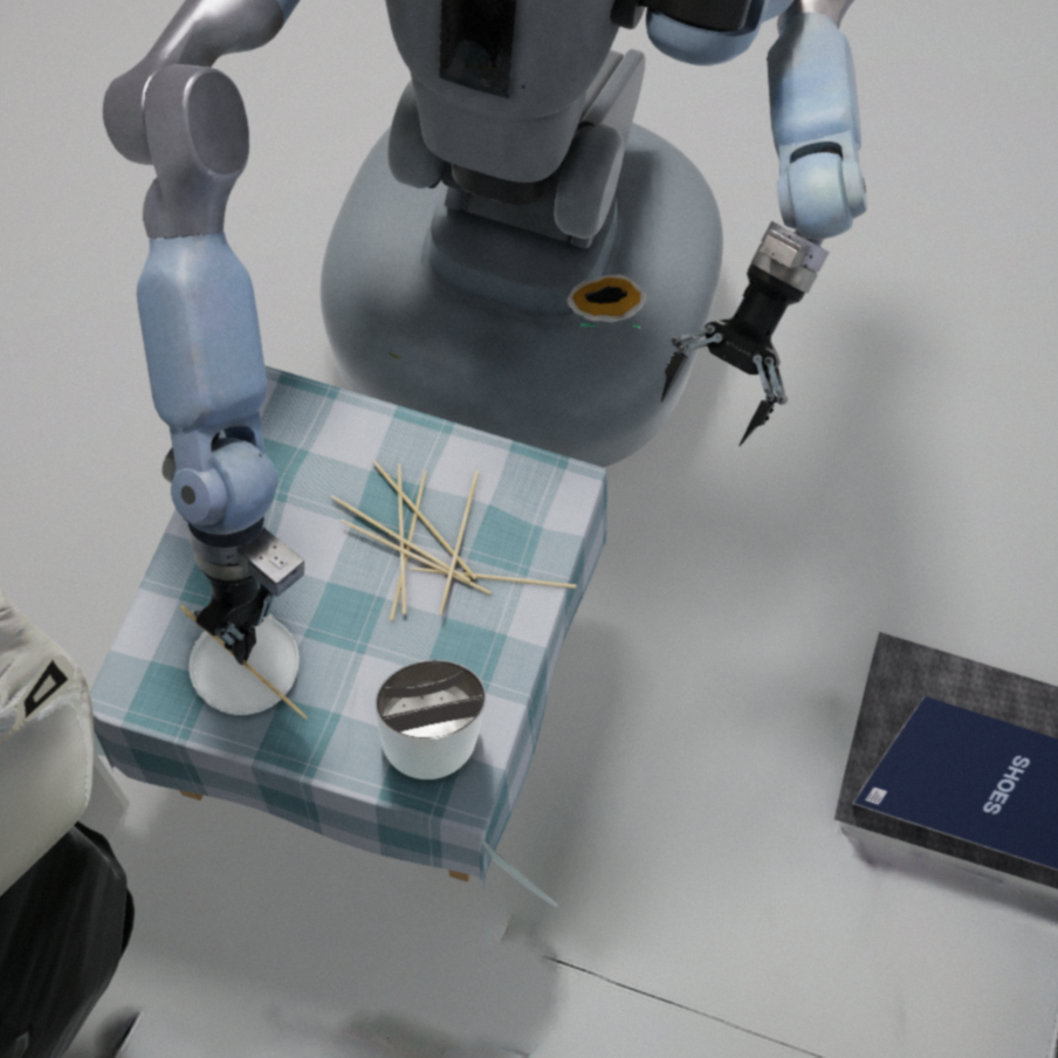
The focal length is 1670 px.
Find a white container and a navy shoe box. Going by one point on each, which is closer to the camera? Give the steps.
White container: at (430, 693), depth: about 185.6 cm
Navy shoe box: at (931, 778), depth: about 228.3 cm
Comparison: 185.6 < 228.3
Closer to the camera: white container
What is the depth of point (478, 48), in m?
1.745
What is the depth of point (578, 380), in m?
2.341
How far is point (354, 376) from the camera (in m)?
2.413
